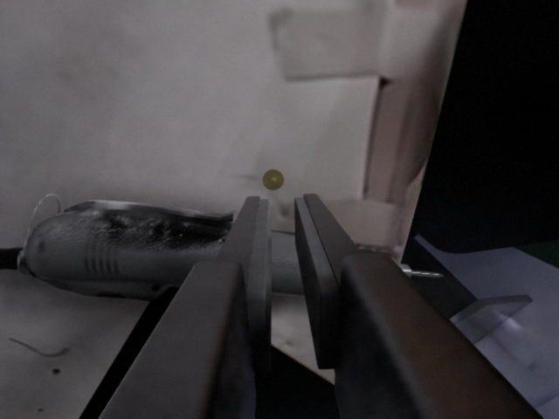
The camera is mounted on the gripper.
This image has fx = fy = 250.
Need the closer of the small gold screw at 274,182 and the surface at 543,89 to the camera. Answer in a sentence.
Of the small gold screw at 274,182 and the surface at 543,89, the camera is closer to the small gold screw at 274,182.
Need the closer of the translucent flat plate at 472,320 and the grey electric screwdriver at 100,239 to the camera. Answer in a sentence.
Of the translucent flat plate at 472,320 and the grey electric screwdriver at 100,239, the camera is closer to the grey electric screwdriver.
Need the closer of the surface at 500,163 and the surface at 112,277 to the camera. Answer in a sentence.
Of the surface at 500,163 and the surface at 112,277, the camera is closer to the surface at 112,277.
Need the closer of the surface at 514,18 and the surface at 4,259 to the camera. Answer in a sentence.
Of the surface at 514,18 and the surface at 4,259, the camera is closer to the surface at 4,259.
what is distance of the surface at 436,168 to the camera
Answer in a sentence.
The distance between the lens and the surface at 436,168 is 0.498m.
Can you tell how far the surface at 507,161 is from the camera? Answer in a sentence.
From where the picture was taken, the surface at 507,161 is about 0.496m away.
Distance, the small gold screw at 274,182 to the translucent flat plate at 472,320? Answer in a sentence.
A string stretched from the small gold screw at 274,182 to the translucent flat plate at 472,320 would measure 0.687m.
